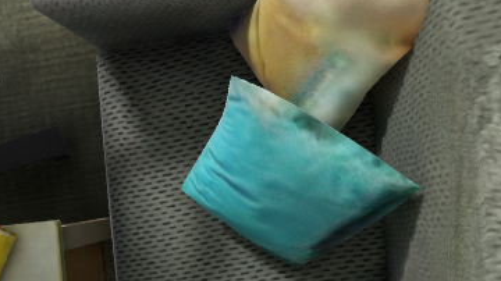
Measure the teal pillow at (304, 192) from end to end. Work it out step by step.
Real size ≈ 26.8 cm
Opposite edges: (214, 133), (360, 230)
Size in the image = √((360 − 214)² + (230 − 133)²) = 175 px
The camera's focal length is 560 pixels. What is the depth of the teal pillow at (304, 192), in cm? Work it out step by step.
Depth = focal length × real size / size in the image = 560 × 26.8 / 175 = 85.8 cm
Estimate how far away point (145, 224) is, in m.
1.013
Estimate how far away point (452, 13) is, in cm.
68.4
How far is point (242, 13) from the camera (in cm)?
95.8
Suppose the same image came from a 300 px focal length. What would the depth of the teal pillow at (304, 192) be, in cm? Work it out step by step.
Depth = focal length × real size / size in the image = 300 × 26.8 / 175 = 45.9 cm
